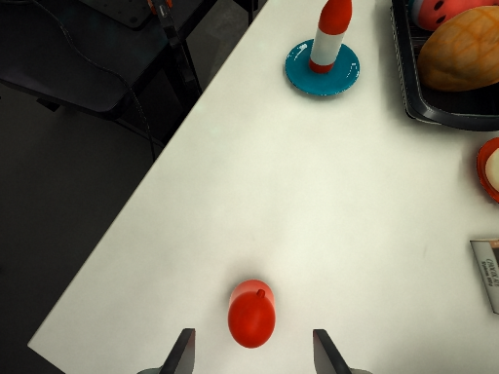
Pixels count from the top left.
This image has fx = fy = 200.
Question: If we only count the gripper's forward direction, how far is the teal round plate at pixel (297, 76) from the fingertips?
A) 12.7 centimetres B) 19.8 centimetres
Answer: A

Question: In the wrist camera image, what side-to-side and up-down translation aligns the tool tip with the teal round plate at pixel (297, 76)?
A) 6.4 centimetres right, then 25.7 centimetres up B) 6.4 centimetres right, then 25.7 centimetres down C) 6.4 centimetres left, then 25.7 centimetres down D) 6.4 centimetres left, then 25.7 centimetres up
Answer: A

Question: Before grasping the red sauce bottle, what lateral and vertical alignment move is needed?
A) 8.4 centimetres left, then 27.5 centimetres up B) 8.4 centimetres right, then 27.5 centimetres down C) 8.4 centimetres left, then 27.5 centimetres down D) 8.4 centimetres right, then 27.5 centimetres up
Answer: D

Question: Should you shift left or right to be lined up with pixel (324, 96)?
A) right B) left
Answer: A

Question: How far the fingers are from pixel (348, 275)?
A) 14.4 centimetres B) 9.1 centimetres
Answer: A

